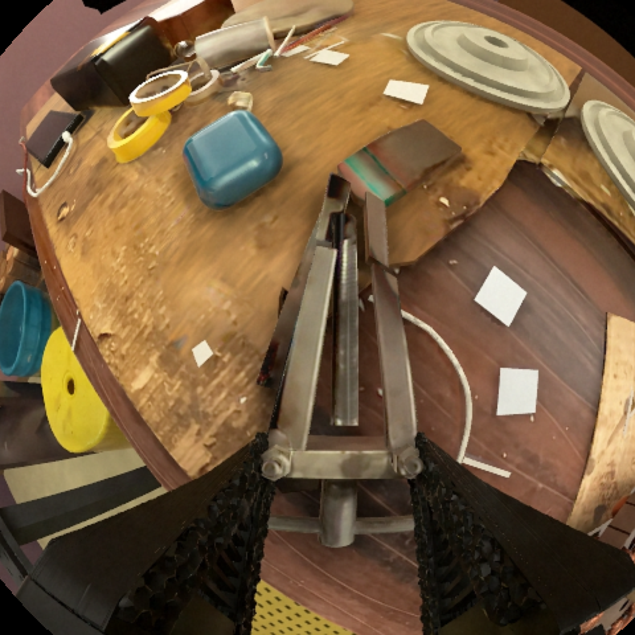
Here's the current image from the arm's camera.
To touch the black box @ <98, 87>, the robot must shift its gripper 22.0 centimeters left, 21.9 centimeters up and 12.1 centimeters forward.
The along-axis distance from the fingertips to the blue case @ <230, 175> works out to 5.3 centimeters.
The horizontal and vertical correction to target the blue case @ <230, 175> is 5.1 centimeters left and 9.3 centimeters up.
